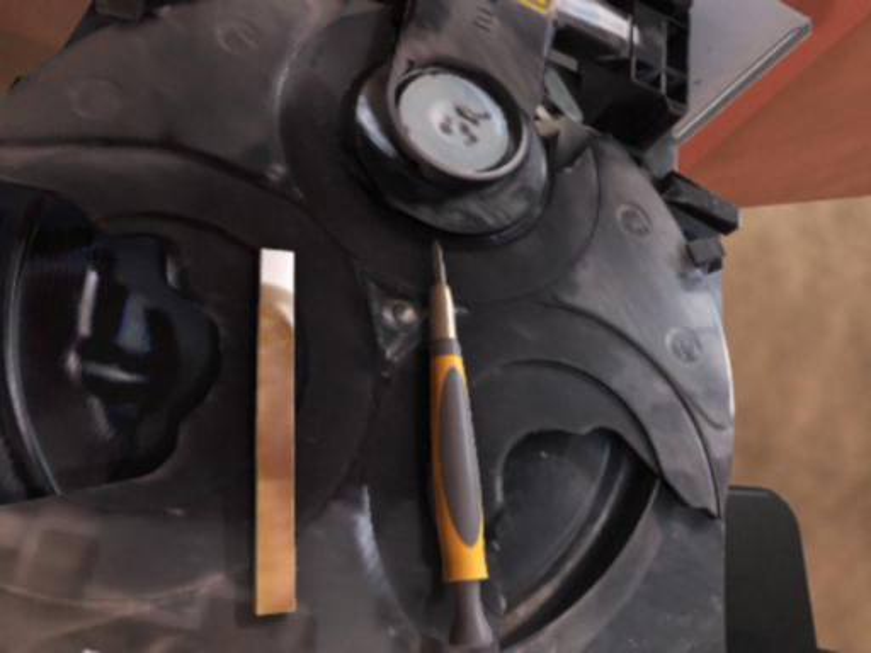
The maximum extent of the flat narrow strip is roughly 0.095 metres.
